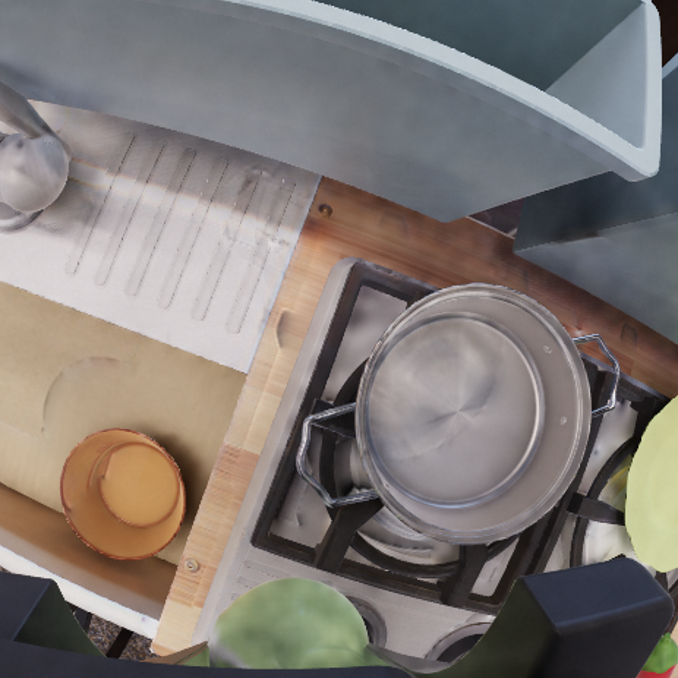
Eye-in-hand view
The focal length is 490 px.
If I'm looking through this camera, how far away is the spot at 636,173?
Roughly 7.5 cm from the viewpoint.
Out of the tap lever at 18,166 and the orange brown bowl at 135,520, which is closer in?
Should be the tap lever.
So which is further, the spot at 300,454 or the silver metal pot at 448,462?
The silver metal pot at 448,462 is deeper.
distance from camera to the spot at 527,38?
The depth is 10.9 cm.
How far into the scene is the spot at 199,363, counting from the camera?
Looks like 31.3 cm.
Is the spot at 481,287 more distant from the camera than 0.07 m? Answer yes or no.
yes
